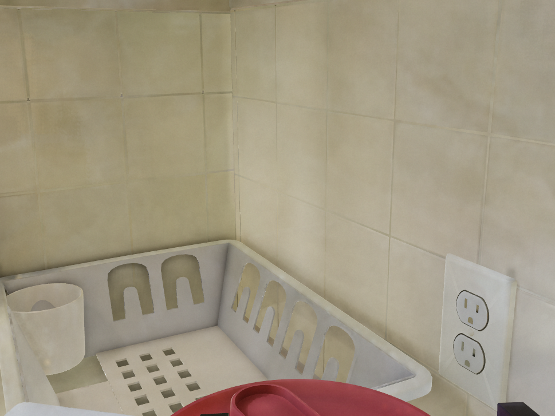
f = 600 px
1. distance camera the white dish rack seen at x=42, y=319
67.8 centimeters.
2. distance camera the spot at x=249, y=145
82.4 centimeters.
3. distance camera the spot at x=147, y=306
85.9 centimeters.
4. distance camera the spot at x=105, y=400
67.5 centimeters.
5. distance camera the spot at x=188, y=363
75.2 centimeters.
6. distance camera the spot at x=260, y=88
77.3 centimeters.
